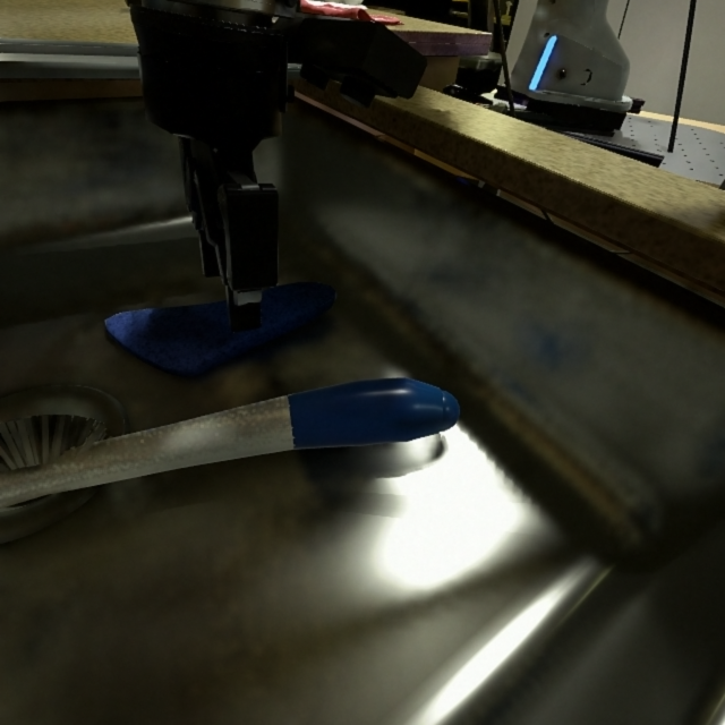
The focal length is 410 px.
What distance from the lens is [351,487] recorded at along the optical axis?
25.1 cm

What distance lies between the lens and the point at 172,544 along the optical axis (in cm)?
21.9

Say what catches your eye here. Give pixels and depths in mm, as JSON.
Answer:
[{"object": "blue sponge", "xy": [197, 342], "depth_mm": 314}]

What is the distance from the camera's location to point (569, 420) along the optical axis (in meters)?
0.273

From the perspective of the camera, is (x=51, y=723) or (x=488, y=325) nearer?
(x=51, y=723)

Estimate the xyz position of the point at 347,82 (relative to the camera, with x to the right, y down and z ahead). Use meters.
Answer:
(-0.009, -0.157, 0.230)

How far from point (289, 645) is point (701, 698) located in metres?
0.156

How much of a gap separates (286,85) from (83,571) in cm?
27.9

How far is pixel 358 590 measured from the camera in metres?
0.208

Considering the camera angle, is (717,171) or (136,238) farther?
(717,171)

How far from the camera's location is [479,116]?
0.318 metres

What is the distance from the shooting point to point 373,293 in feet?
1.290

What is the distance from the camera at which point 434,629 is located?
198 millimetres

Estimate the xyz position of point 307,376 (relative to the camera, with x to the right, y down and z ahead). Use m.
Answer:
(-0.042, 0.011, 0.315)

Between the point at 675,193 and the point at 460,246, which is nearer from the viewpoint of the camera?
the point at 675,193

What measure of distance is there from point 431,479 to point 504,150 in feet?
0.693

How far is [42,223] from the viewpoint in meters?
0.407

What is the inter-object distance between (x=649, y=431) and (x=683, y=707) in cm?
16.9
